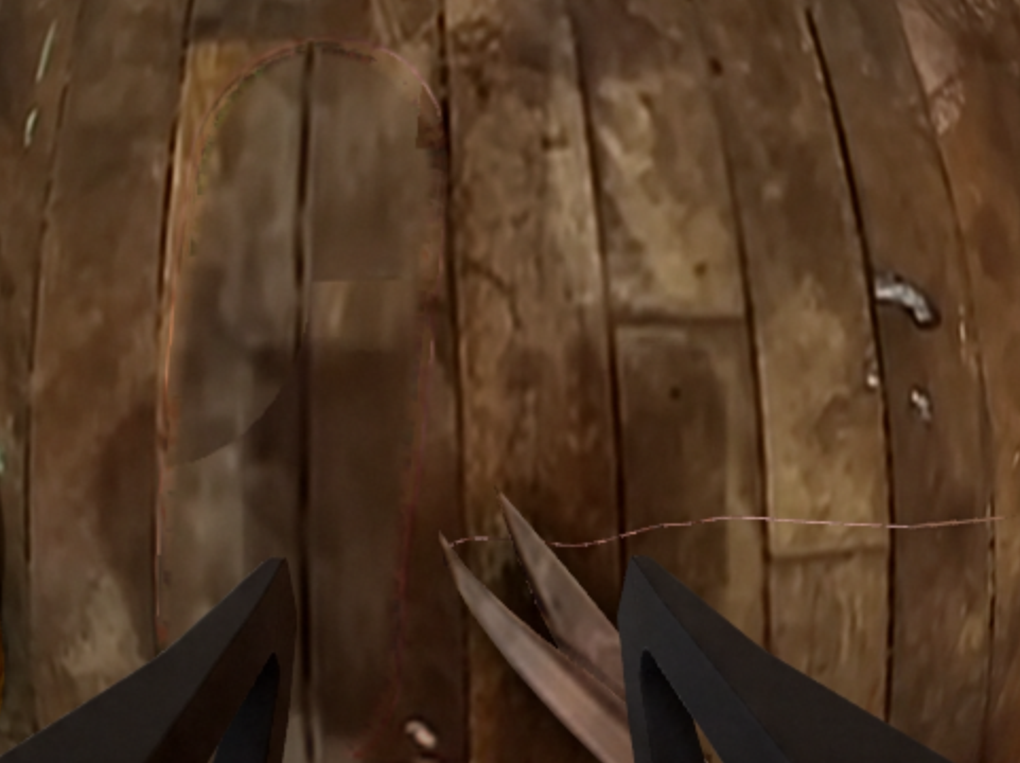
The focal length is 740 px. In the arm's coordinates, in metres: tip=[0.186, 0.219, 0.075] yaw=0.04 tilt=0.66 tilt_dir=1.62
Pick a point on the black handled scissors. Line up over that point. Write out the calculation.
Black handled scissors: at (590, 668)
Where the gripper would land: (455, 566)
Offset right in the image ≈ 0.028 m
Offset up in the image ≈ -0.023 m
Image right, in the arm's axes = (cos(yaw), sin(yaw)) = (cos(0.04), sin(0.04)) = (0.999, 0.040)
Image up, in the arm's axes = (-sin(yaw), cos(yaw)) = (-0.040, 0.999)
Move = offset right × image right + offset up × image up = 0.028 × (0.999, 0.040) + (-0.023) × (-0.040, 0.999) = (0.029, -0.022) m
Target = tip + move = (0.186, 0.219) + (0.029, -0.022) = (0.215, 0.197) m
Length of the move = √(0.029² + (-0.022)²) = 0.036 m
Lined up already (within 0.02 m)? 0.036 ≥ 0.02, so no
